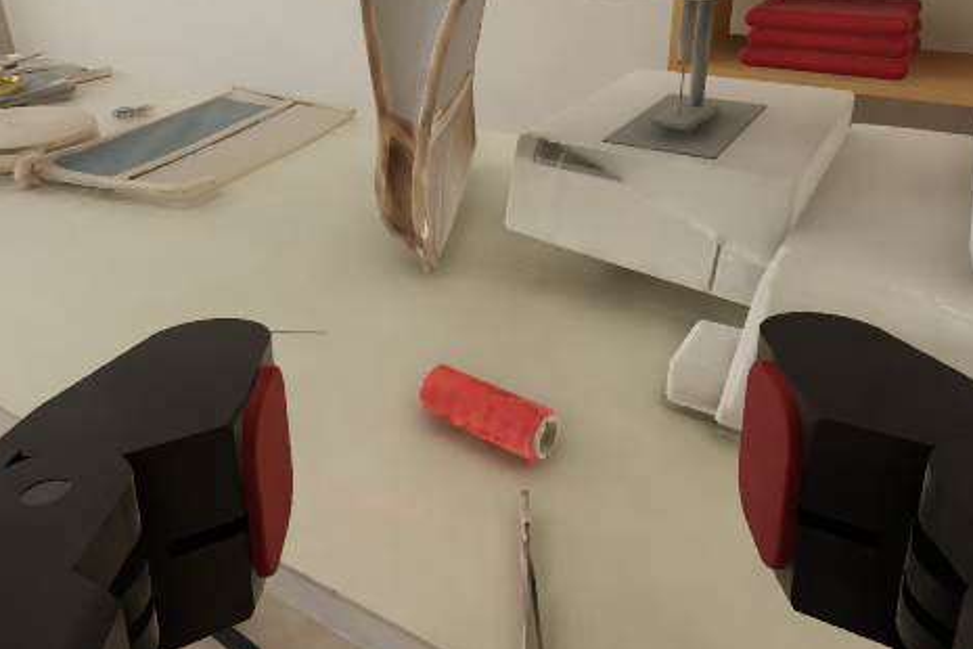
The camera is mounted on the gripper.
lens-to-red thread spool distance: 10.0 in.
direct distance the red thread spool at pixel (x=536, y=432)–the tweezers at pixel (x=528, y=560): 1.9 in.
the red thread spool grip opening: 0.7 in.
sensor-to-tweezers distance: 8.4 in.
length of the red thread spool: 2.0 in.
